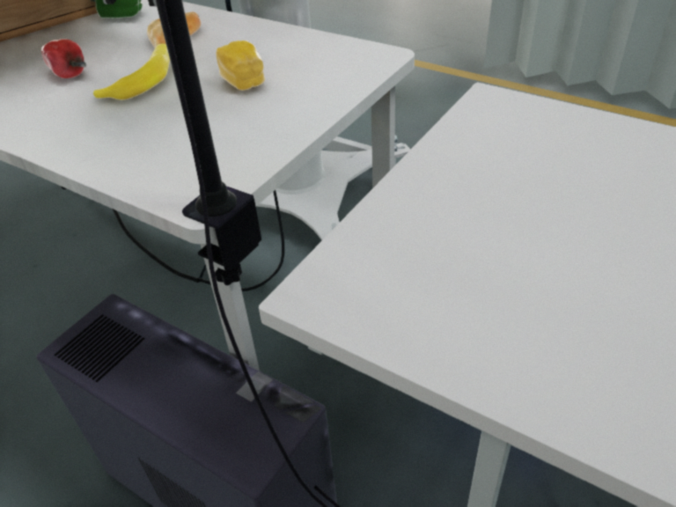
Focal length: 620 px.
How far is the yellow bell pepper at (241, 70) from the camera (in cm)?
108.8
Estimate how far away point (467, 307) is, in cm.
66.9
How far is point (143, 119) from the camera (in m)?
1.012
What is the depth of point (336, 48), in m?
1.173
